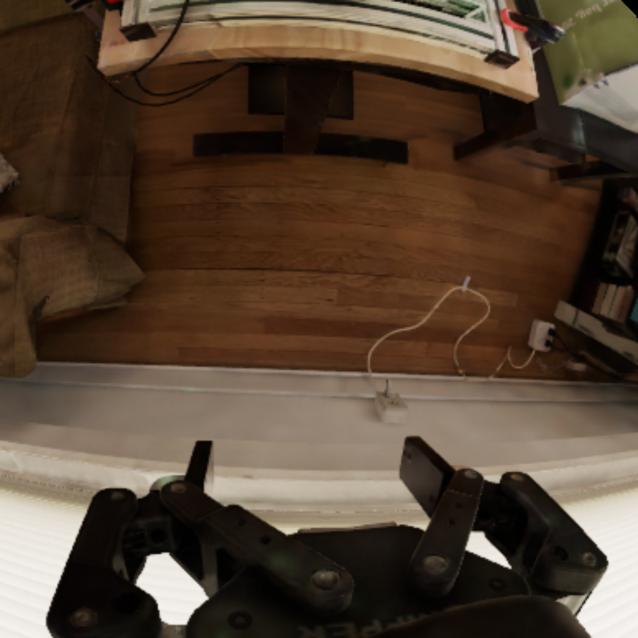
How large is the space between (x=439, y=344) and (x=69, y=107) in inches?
49.80

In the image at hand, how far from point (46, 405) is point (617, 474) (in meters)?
1.39

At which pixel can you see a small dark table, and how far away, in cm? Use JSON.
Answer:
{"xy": [540, 134], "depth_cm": 70.6}

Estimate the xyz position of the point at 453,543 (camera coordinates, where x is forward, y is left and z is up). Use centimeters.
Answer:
(7.3, -3.5, -5.2)

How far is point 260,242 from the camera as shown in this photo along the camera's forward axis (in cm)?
111.4

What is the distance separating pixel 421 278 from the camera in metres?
1.19

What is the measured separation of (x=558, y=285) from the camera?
1.24m

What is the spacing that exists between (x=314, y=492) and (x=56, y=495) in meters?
0.34

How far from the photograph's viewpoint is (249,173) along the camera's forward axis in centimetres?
106.8

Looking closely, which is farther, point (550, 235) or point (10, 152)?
point (550, 235)

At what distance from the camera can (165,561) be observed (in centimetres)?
28.8

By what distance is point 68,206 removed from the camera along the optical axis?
2.088 ft

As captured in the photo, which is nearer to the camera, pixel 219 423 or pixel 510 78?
pixel 510 78

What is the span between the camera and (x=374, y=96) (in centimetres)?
105.5

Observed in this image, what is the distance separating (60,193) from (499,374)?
1474 mm

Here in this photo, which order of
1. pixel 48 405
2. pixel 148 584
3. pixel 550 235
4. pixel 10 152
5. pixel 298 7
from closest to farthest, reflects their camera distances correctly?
pixel 148 584, pixel 298 7, pixel 10 152, pixel 48 405, pixel 550 235

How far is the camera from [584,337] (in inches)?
51.28

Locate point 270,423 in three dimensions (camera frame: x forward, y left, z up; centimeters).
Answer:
(86.1, 11.6, -25.4)
